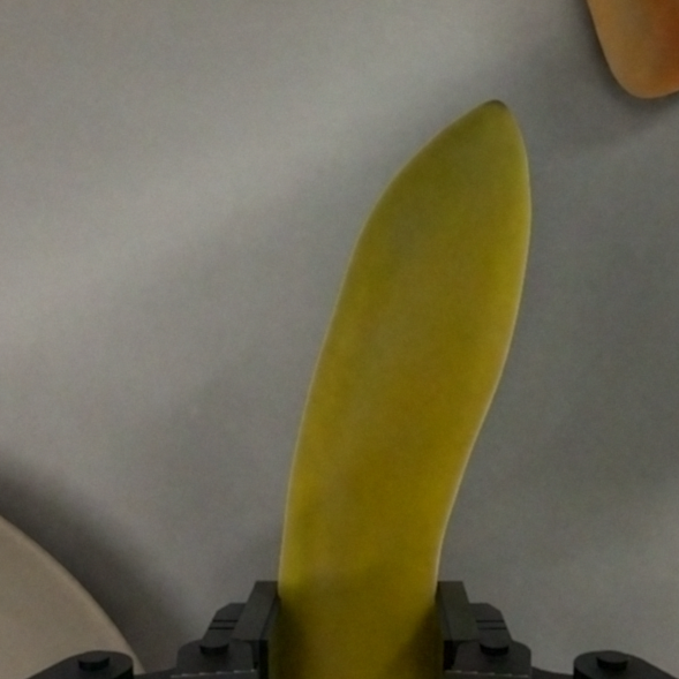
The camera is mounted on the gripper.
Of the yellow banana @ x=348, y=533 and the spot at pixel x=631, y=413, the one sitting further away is the spot at pixel x=631, y=413.
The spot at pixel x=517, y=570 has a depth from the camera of 25.0 cm.
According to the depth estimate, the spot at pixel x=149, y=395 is 24.9 cm from the camera.
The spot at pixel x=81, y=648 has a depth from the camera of 24.3 cm.
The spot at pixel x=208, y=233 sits 24.8 cm from the camera.
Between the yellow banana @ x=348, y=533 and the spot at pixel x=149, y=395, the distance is 9.6 cm.
